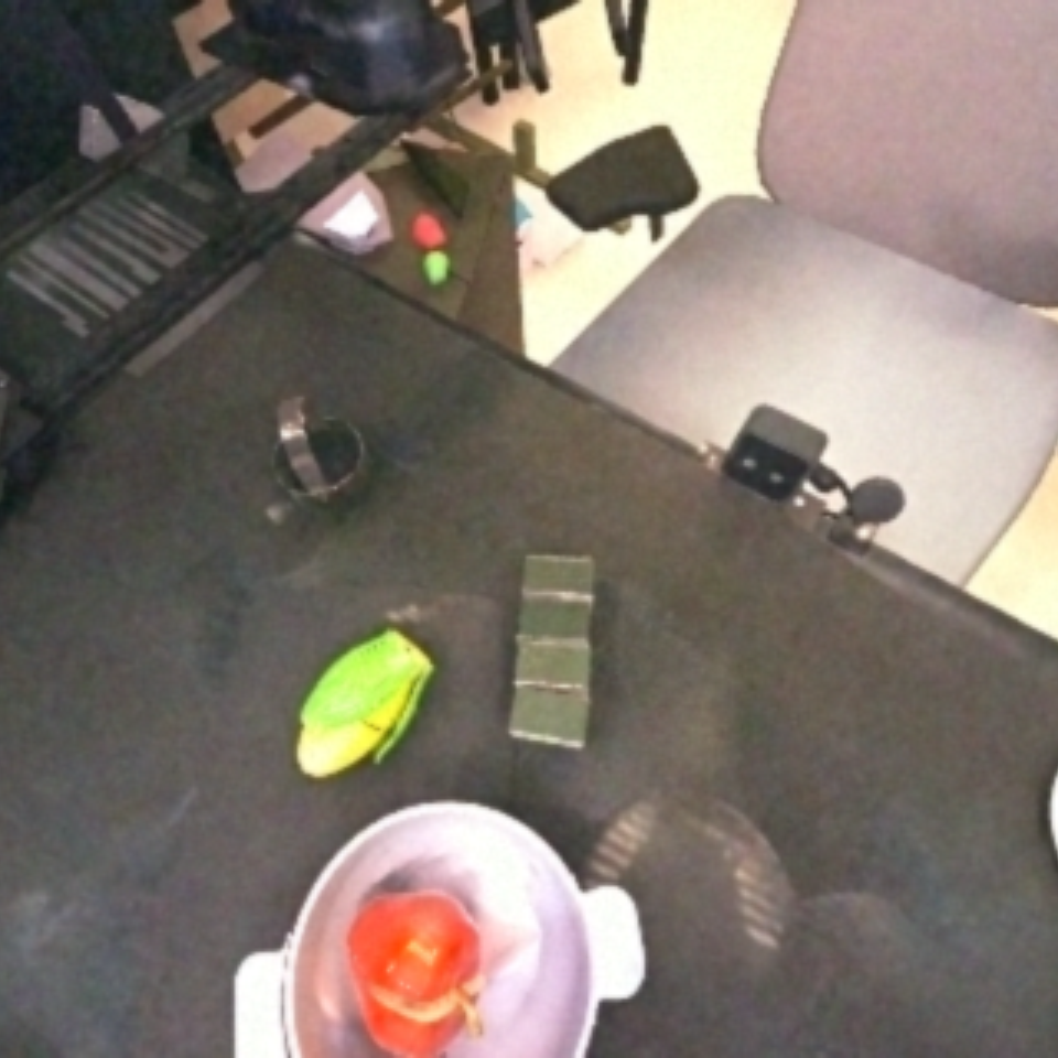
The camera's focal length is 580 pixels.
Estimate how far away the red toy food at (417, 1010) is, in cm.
22.2
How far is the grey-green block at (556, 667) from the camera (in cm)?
28.2
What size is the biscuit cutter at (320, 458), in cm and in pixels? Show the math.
True size ~ 7.3 cm
Opposite edges: (278, 416), (363, 502)
Size in pixels = sqrt((363 - 278)**2 + (502 - 416)**2) = 121 px
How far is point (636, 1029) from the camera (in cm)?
25.7
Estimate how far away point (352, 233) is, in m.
0.715
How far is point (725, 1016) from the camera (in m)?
0.258
